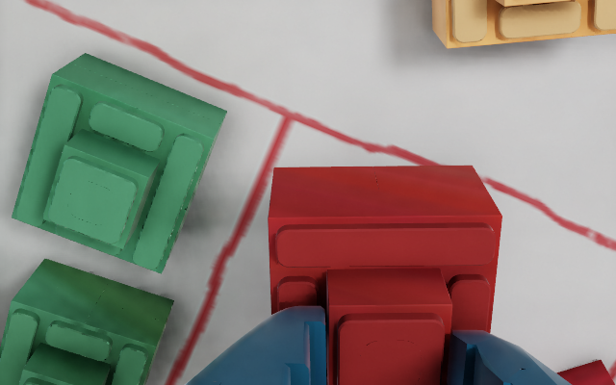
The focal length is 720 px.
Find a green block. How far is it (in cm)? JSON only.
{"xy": [120, 133], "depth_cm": 13.4}
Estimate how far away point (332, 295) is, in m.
0.09
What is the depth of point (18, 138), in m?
0.16
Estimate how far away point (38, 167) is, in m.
0.14
